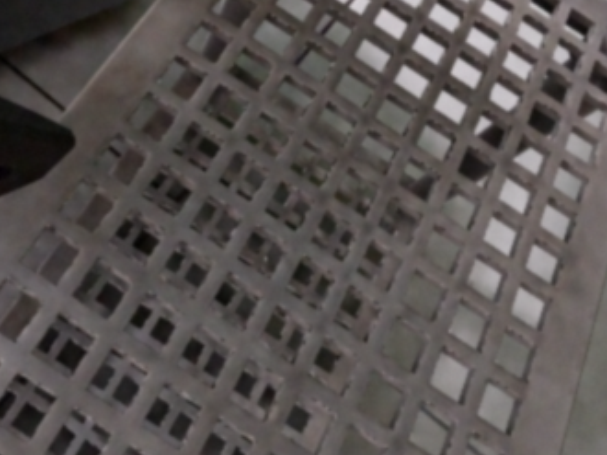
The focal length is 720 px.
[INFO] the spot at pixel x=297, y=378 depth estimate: 23.5 cm
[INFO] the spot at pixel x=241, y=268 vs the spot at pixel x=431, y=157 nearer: the spot at pixel x=241, y=268
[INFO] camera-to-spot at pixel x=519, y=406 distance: 26.2 cm
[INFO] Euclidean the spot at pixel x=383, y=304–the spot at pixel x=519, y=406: 5.7 cm
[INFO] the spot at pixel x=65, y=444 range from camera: 42.9 cm
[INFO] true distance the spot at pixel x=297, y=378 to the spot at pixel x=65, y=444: 25.2 cm
